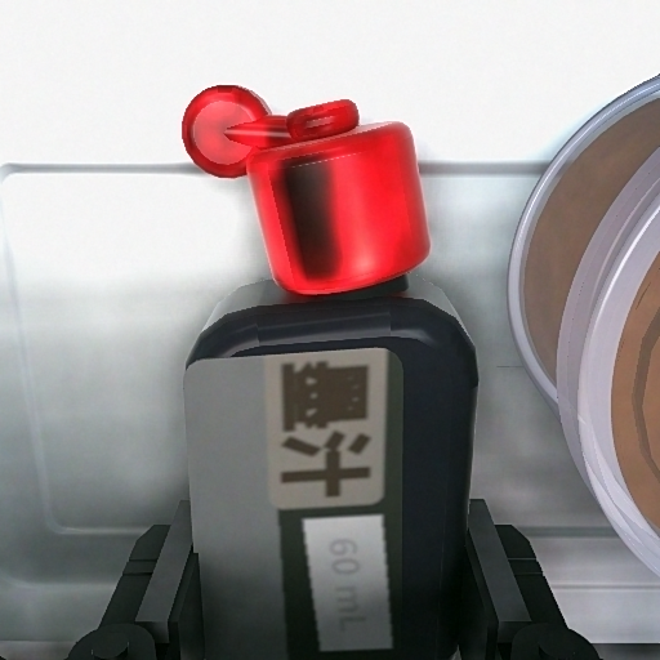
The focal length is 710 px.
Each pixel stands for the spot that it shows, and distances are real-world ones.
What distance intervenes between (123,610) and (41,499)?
0.05 meters

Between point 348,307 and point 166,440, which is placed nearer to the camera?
point 348,307

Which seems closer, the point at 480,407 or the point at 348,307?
the point at 348,307

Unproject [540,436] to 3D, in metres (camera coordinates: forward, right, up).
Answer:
(0.151, 0.045, -0.023)

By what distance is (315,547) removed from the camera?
0.12 m

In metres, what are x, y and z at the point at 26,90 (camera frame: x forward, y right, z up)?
(0.128, -0.055, 0.043)

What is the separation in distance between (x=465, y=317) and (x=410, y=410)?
1.37 inches

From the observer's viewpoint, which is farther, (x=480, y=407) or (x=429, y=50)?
(x=480, y=407)

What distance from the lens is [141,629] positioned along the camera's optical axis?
104 mm

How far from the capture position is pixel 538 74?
0.416ft

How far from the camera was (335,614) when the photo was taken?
0.417ft

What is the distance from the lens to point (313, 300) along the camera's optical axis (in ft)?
0.38

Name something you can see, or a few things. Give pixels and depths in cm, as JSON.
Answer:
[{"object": "black bottle", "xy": [284, 428], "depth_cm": 11.5}]

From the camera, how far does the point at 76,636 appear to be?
6.65 inches

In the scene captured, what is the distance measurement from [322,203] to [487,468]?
7.8 centimetres

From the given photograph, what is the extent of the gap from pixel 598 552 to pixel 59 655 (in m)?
0.13

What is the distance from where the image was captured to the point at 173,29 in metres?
0.12

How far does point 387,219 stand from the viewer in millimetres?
106
